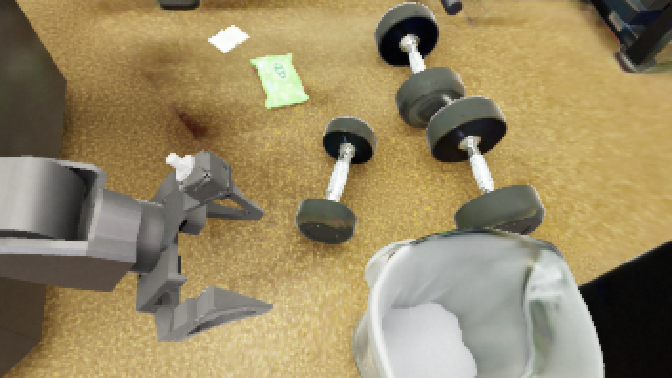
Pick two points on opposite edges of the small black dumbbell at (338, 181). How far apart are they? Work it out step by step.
Actual size ≈ 24.8 cm
Opposite edges: (318, 242), (359, 120)
Size in pixels = sqrt((359 - 318)^2 + (242 - 120)^2) = 129 px
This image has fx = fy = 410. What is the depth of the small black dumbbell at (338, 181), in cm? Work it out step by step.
Depth = focal length * actual size / size in pixels = 410 * 24.8 / 129 = 78.8 cm
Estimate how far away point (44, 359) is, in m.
0.613
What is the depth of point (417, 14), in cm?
91.5
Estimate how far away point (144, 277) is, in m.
0.329
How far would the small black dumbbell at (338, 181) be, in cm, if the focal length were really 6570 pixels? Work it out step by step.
Depth = focal length * actual size / size in pixels = 6570 * 24.8 / 129 = 1263.1 cm
